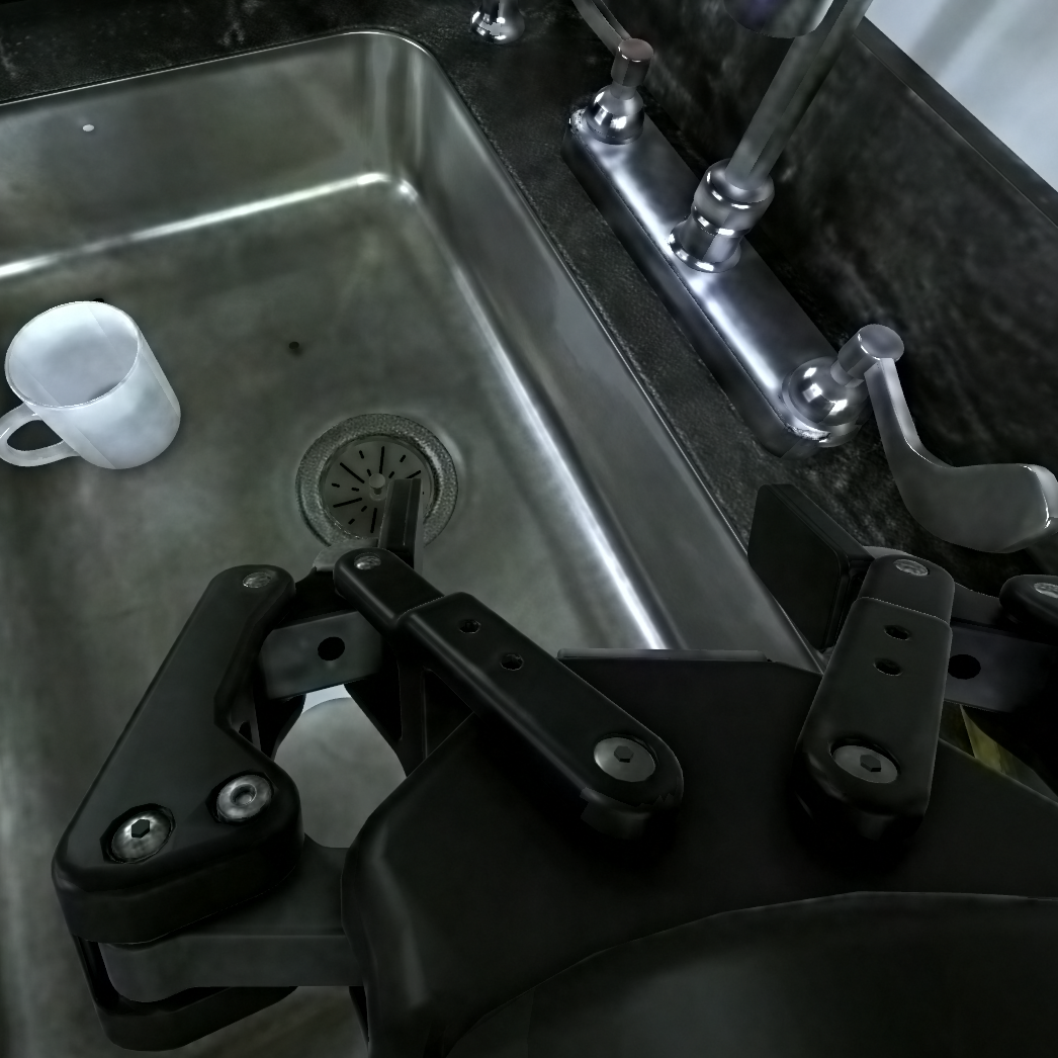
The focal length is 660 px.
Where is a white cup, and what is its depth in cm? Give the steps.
Position in the image: (73, 384)
Endpoints: (83, 458), (88, 301)
Size in pixels = √((88 − 83)² + (458 − 301)²) = 157 px
True size ≈ 10.0 cm
Distance = focal length × true size / size in pixels = 660 × 10.0 / 157 = 42.0 cm
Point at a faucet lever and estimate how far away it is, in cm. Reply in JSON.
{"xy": [961, 518], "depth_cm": 22.2}
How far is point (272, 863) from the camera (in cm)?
6.8
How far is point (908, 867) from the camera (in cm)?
6.5
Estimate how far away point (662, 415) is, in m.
0.328
